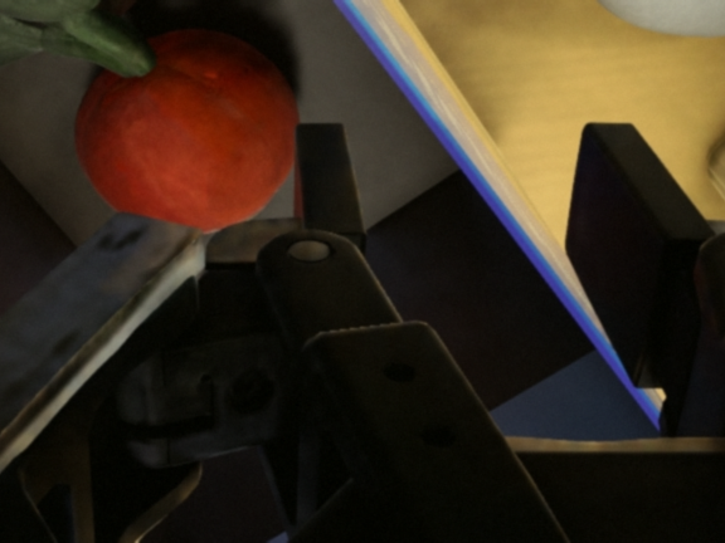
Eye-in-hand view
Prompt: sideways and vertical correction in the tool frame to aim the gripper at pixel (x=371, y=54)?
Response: Go 0.015 meters right and 0.072 meters down.

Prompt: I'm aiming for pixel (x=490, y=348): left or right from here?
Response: Pixel (x=490, y=348)? right.

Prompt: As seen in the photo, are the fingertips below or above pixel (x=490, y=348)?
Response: In the photo, the fingertips are above pixel (x=490, y=348).

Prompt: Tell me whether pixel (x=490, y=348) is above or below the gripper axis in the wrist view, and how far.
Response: Estimate: 0.125 meters down.

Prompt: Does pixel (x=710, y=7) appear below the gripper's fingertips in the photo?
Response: No.

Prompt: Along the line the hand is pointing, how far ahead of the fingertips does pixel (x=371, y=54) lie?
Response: About 0.262 meters, forward only.

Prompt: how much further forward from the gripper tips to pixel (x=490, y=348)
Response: 0.141 meters.

